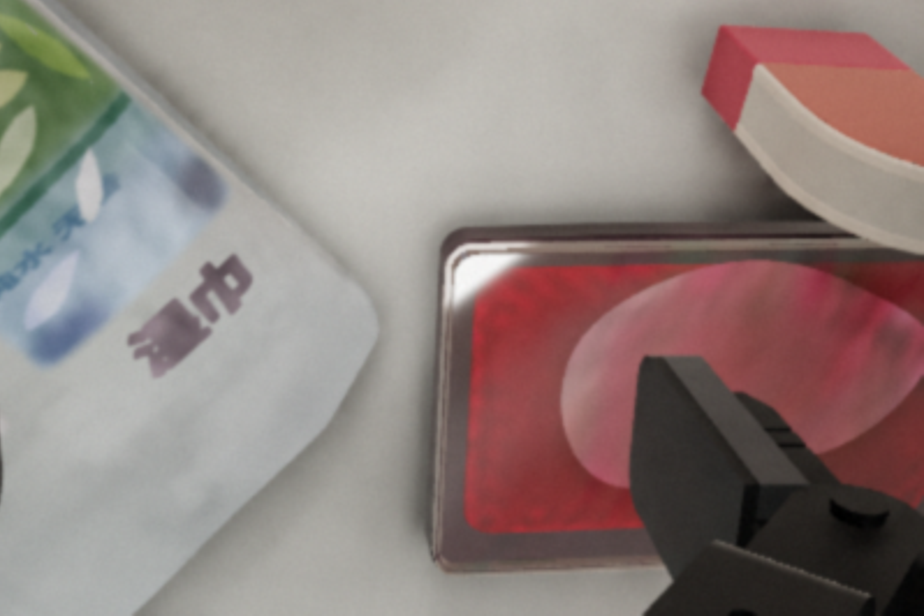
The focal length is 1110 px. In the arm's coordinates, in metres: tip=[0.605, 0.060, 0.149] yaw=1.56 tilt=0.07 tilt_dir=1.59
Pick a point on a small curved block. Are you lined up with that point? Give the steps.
Small curved block: at (816, 121)
Where the gripper would land: (289, 243)
Gap right in the picture ~ 0.092 m
Gap up in the picture ~ 0.030 m
Picture right, in the arm's axes = (cos(yaw), sin(yaw)) = (cos(1.56), sin(1.56)) = (0.011, 1.000)
Picture up, in the arm's axes = (-sin(yaw), cos(yaw)) = (-1.000, 0.011)
Move = gap right * picture right + gap up * picture up = 0.092 * (0.011, 1.000) + 0.030 * (-1.000, 0.011) = (-0.029, 0.092) m
New position = tip + move = (0.605, 0.060) + (-0.029, 0.092) = (0.576, 0.152) m
Distance to move = sqrt((-0.029)**2 + 0.092**2) = 0.096 m
Lined up (within 0.02 m)? 0.096 >= 0.02, so no
